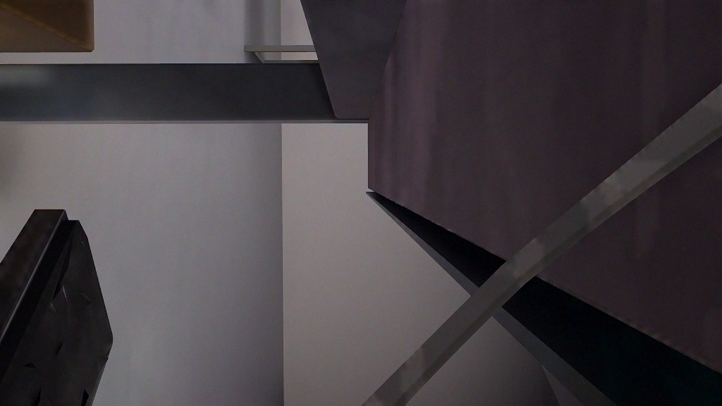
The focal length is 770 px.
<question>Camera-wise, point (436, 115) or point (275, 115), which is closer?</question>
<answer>Point (436, 115).</answer>
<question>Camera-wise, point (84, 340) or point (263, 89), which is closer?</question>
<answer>Point (84, 340).</answer>
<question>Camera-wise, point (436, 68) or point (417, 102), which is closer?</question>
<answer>Point (436, 68).</answer>
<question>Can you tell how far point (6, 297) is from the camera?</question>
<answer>~0.088 m.</answer>
